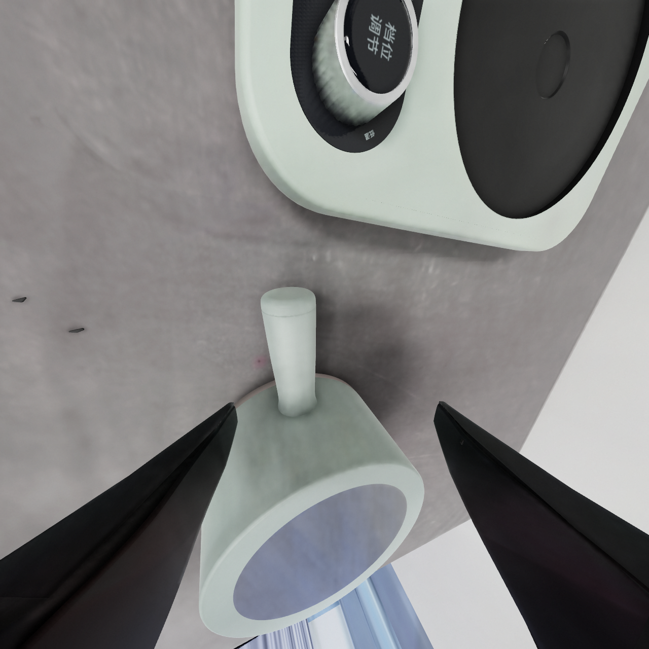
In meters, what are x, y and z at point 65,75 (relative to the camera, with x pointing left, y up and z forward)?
(0.111, 0.107, 0.101)

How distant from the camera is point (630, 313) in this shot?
35.1cm

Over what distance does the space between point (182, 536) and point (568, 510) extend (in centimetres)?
8.6

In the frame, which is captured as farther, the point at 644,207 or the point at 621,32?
the point at 644,207

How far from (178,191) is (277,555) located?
0.209 m

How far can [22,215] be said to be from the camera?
0.364 ft

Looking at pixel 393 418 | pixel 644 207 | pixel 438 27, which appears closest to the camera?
pixel 438 27

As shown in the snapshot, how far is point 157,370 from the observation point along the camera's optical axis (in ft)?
0.524

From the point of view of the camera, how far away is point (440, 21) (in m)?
0.099

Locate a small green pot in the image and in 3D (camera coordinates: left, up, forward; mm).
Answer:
[308, 455], at (9, -74, 134)

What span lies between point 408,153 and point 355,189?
0.107ft

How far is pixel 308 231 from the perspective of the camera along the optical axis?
0.537 ft

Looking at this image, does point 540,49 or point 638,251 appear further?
point 638,251

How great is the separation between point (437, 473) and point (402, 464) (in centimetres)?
31.3

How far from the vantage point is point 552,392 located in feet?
1.448

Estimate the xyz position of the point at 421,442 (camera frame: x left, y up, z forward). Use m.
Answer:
(-0.135, -0.165, 0.328)

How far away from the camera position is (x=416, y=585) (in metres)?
0.821

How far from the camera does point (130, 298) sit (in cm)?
13.9
